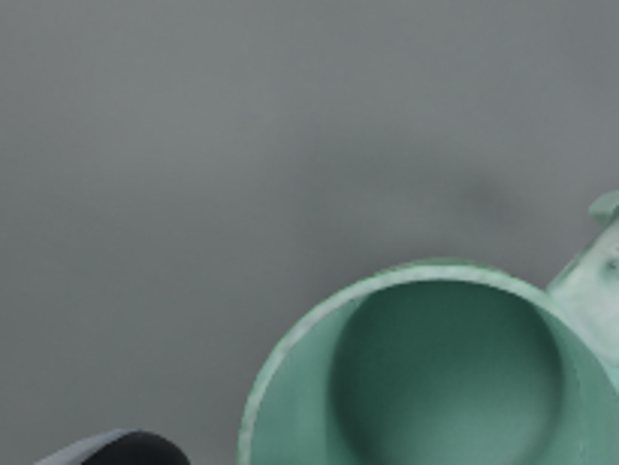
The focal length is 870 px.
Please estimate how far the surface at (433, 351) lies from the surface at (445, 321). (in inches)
0.4 inches
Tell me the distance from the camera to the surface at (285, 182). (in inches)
11.2 inches
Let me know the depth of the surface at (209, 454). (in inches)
11.4 inches
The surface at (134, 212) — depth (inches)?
11.5 inches
